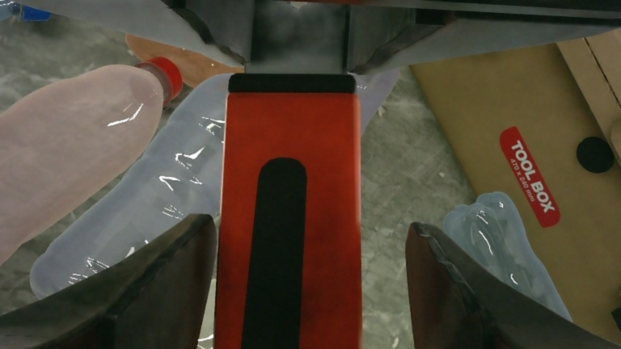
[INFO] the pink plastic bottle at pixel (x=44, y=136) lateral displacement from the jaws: 131 mm to the left.
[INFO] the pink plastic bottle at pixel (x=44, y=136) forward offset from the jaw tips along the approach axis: 105 mm.
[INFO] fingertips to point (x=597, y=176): 357 mm.
